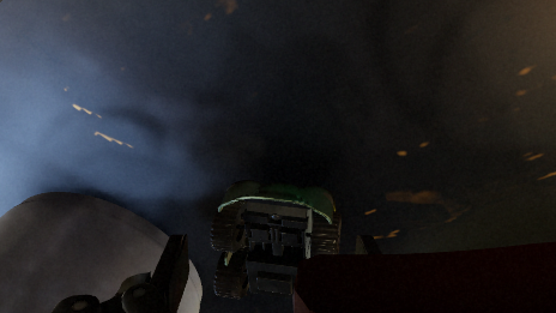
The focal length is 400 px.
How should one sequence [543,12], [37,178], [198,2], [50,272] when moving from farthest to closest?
[37,178], [50,272], [198,2], [543,12]

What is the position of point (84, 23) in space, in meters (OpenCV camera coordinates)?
(-0.092, -0.063, 0.193)

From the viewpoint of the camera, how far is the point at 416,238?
23.3 centimetres

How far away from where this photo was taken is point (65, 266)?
0.214 m

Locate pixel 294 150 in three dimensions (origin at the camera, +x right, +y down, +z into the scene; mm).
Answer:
(8, -3, 213)

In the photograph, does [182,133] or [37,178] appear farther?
[37,178]

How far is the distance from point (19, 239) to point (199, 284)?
12.4cm

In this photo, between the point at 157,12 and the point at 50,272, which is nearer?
the point at 157,12

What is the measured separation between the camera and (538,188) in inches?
7.81

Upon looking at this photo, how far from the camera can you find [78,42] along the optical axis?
200 mm

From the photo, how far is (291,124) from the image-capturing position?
0.204 meters

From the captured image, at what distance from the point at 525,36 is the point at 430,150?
6.1 cm

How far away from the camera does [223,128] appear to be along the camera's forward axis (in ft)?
0.702

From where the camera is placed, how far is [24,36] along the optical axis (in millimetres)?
204

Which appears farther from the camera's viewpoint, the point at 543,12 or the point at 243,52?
the point at 243,52

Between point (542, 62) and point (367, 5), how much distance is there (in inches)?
2.86

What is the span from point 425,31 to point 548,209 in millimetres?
114

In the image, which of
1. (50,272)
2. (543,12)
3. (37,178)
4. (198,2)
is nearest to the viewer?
(543,12)

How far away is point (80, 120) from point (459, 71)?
198 mm

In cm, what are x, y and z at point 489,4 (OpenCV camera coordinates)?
(7.9, -5.7, 15.6)

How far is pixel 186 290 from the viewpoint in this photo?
10.64 inches

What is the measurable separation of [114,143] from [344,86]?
0.451 ft

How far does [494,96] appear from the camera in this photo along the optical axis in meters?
0.176
